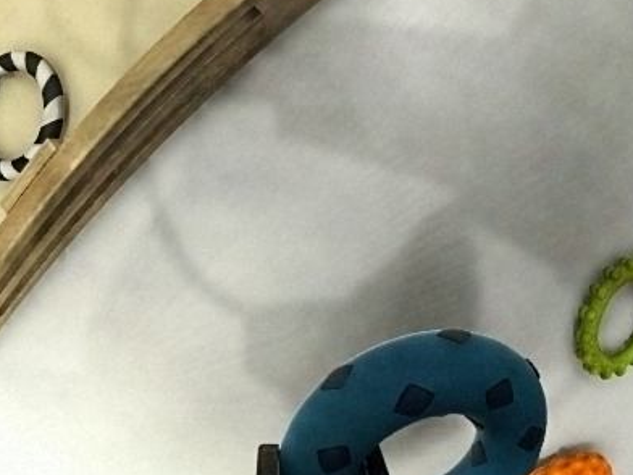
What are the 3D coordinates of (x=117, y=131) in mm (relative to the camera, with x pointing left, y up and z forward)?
(59, 31, 108)

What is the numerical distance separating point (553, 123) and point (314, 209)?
0.386 ft

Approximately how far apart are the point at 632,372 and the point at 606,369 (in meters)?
0.043

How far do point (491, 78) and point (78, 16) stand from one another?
0.606 ft

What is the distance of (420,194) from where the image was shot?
6.47 inches

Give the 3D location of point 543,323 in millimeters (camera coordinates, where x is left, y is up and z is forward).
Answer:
(-113, -44, 179)

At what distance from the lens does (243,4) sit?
0.099 m

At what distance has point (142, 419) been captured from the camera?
17.8cm

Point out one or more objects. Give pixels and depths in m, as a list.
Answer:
- blue ring [315, 474]: 0.106 m
- light green ring [590, 312]: 0.168 m

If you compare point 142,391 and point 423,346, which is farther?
point 142,391

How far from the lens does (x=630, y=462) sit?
0.681 feet

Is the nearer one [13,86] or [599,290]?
[13,86]

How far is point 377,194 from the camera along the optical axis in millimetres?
163

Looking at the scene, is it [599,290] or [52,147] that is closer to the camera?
[52,147]

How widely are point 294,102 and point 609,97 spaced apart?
15.8 cm

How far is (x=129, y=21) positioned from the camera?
14.2 centimetres

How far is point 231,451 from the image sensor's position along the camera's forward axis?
7.19 inches

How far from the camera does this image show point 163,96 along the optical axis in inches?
4.69
